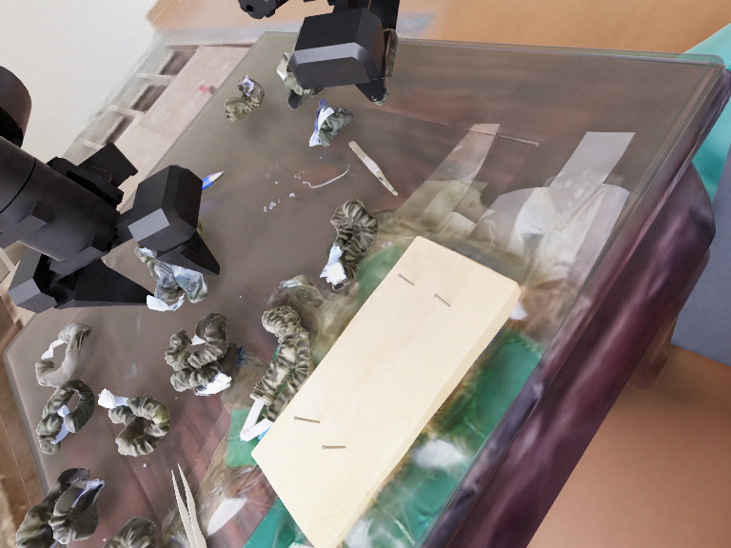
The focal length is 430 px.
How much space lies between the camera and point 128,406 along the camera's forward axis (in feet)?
1.21

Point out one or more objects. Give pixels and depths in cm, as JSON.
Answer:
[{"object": "beige nail board", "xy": [353, 453], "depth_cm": 24.7}, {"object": "olive scrunchie", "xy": [351, 214], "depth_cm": 32.9}]

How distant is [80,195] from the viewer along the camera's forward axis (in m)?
0.31

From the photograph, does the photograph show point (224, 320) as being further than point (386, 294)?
Yes

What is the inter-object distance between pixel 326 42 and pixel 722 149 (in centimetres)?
67.4

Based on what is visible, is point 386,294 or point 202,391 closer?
point 386,294

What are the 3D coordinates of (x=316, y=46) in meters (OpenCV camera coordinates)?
(-0.032, -0.150, 0.281)

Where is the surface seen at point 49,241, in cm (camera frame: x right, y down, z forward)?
(-22.3, -2.3, 30.0)

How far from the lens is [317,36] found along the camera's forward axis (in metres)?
0.28

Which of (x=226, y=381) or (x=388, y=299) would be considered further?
(x=226, y=381)

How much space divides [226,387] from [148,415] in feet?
0.24

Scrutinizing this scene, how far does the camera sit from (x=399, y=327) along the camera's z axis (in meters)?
0.27

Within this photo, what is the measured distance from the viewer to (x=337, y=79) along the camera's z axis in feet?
0.96

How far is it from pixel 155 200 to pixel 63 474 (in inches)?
9.58

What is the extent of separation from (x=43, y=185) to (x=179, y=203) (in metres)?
0.09

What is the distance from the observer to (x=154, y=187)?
313mm

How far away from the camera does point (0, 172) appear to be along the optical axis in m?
0.27

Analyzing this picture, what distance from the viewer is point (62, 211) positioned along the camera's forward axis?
297 mm
